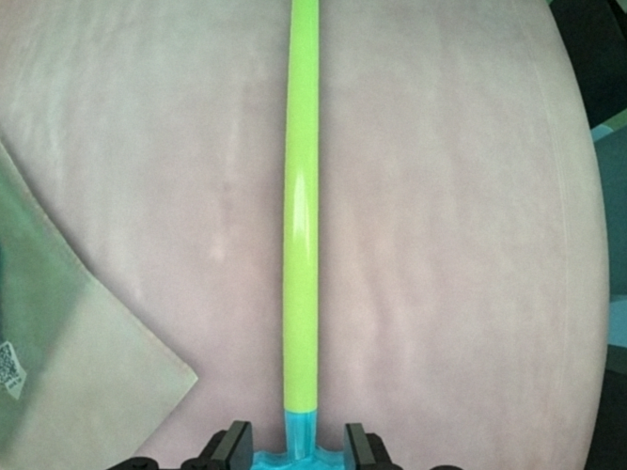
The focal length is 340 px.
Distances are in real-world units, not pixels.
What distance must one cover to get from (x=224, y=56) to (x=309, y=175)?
11.6 centimetres

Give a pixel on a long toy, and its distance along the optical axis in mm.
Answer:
(305, 465), 158 mm

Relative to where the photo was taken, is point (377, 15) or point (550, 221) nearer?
point (550, 221)

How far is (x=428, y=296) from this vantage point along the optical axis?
0.613 feet

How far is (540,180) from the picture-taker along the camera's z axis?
195mm

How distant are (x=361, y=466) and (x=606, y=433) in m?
0.35

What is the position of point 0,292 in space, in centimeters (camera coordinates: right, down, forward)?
(-23.7, 4.3, 17.6)

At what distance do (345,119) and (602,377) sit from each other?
10.72 inches

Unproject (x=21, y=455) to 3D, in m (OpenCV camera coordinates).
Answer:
(-0.249, 0.186, 0.165)

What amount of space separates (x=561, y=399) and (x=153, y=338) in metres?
0.28

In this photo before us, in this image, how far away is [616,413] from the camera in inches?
8.49

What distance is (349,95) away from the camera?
0.665ft

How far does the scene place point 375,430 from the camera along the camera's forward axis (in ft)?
0.58

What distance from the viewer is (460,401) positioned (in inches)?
7.02

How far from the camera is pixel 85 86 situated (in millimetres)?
208

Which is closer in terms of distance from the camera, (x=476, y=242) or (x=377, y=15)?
(x=476, y=242)

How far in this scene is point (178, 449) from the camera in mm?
176
